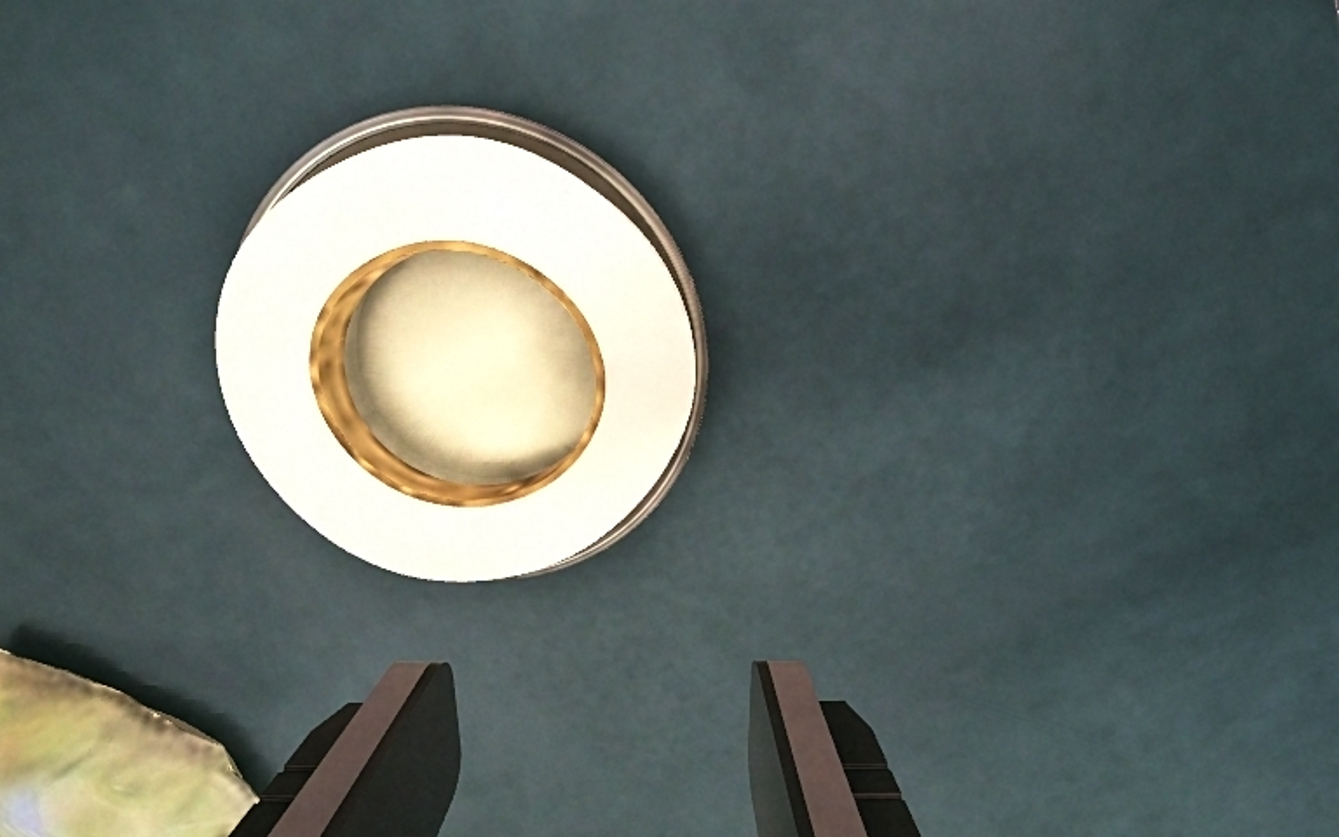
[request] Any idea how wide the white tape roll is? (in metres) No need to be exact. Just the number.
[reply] 0.12
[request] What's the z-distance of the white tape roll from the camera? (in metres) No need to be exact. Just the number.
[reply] 0.15
